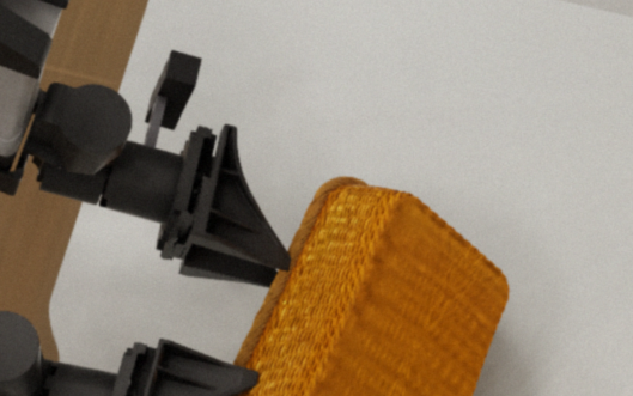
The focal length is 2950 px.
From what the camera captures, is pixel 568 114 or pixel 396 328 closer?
pixel 396 328

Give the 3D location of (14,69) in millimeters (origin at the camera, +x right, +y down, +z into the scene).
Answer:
(-217, -92, 2126)

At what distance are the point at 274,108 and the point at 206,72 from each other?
0.069 metres

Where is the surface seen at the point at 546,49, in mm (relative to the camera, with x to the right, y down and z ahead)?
(200, -129, 2569)

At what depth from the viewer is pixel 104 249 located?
8.141 feet

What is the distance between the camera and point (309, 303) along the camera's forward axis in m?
2.292

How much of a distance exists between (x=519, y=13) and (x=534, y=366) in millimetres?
334

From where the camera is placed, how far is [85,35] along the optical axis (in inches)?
136.15

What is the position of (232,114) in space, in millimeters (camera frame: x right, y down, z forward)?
(-72, -72, 2538)

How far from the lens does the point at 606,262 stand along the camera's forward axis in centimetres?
248.2

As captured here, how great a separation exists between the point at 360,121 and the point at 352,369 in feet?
1.147

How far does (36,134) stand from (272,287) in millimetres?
222

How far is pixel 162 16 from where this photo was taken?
8.461ft

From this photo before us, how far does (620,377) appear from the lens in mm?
2437

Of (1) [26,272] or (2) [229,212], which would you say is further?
(1) [26,272]

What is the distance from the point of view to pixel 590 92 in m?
2.551

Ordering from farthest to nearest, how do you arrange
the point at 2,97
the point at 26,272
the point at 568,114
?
the point at 26,272
the point at 568,114
the point at 2,97

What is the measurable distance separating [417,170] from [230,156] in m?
0.228

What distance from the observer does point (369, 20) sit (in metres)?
2.579

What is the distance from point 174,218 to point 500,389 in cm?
32.2

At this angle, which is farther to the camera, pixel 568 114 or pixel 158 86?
pixel 568 114

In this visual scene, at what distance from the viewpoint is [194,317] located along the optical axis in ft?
8.055

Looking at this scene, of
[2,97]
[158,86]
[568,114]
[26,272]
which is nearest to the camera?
[2,97]
